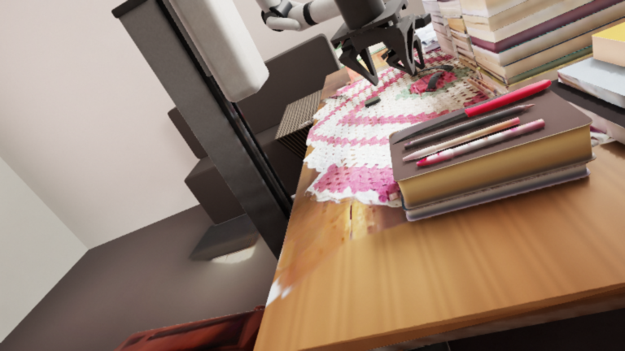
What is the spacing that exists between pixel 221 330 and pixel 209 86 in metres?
0.559

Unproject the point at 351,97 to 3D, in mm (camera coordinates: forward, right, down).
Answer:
(1074, 121, -245)

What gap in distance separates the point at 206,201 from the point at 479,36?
2207 millimetres

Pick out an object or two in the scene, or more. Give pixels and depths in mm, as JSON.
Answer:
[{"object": "pen", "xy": [515, 132], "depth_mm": 387}, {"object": "pale blue book", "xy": [608, 77], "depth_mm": 454}, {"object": "red handled knife", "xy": [535, 88], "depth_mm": 441}]

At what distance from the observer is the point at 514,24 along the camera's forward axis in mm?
573

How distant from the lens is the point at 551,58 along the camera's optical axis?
0.587 m

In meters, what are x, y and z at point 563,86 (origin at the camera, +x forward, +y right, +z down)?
(0.516, 0.377, -0.134)

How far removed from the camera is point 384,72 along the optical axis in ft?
3.748

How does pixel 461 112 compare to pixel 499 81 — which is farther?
pixel 499 81

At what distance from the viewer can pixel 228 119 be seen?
34.77 inches

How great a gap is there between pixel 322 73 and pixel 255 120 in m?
0.603

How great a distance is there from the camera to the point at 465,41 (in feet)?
2.498

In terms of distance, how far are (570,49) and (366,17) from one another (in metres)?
0.385

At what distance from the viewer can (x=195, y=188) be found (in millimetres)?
2457

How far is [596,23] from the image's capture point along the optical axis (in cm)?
56.4

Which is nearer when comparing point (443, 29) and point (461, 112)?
point (461, 112)

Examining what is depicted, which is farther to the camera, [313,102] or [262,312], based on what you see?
[313,102]

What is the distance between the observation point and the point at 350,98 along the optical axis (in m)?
1.061
